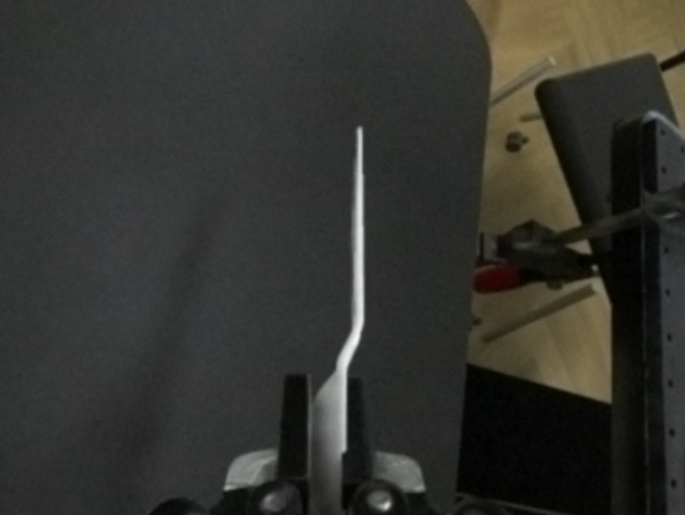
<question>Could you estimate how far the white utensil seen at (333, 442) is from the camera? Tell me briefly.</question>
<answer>Approximately 12.1 centimetres.</answer>
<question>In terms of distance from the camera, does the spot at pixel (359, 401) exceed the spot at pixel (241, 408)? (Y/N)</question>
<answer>N</answer>
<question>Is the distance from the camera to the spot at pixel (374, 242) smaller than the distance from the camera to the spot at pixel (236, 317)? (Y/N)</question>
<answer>N</answer>
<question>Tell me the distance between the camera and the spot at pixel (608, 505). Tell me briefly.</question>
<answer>125.1 centimetres.</answer>
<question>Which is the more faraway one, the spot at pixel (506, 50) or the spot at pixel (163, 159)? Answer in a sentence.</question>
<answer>The spot at pixel (506, 50) is more distant.</answer>
